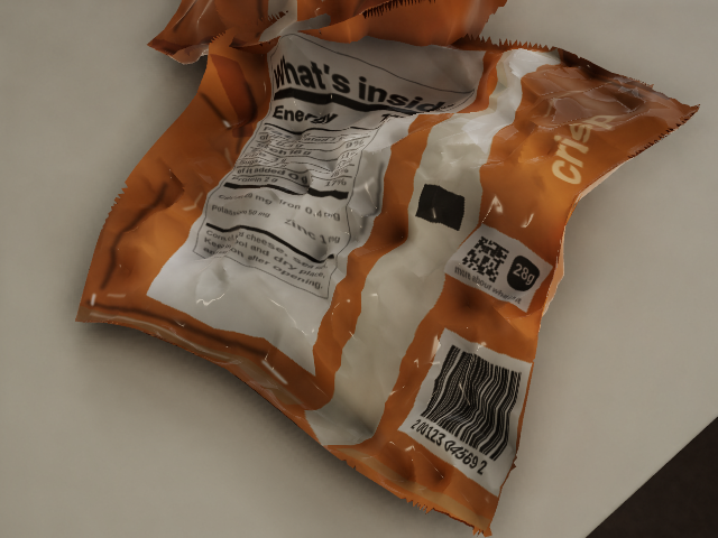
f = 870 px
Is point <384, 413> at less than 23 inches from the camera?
Yes
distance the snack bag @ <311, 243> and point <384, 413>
2.0 inches
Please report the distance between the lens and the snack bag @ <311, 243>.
9.7 inches
